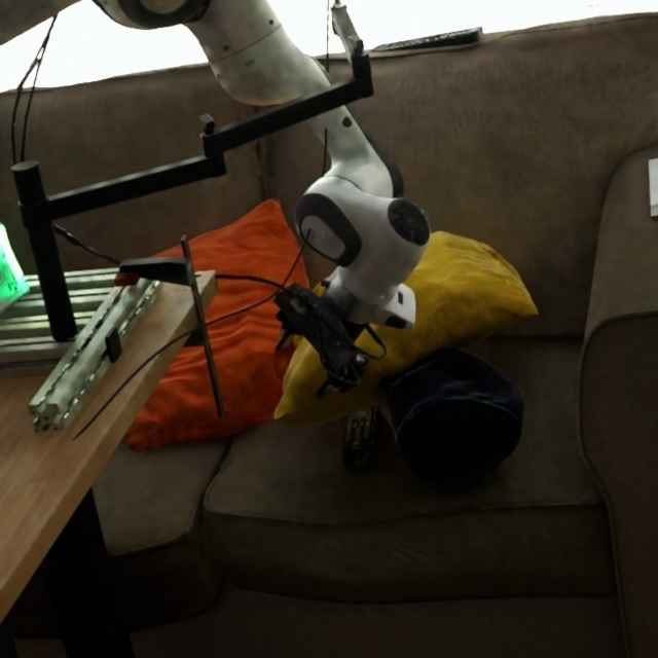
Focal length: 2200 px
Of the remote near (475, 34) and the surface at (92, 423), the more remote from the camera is the remote near (475, 34).
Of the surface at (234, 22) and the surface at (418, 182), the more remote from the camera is the surface at (418, 182).
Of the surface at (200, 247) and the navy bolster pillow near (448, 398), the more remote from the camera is the surface at (200, 247).
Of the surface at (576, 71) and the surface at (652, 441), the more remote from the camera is the surface at (576, 71).
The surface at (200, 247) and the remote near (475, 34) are 0.56 m apart.
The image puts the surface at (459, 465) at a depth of 3.08 m.
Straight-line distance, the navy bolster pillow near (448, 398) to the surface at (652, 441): 0.29 m.
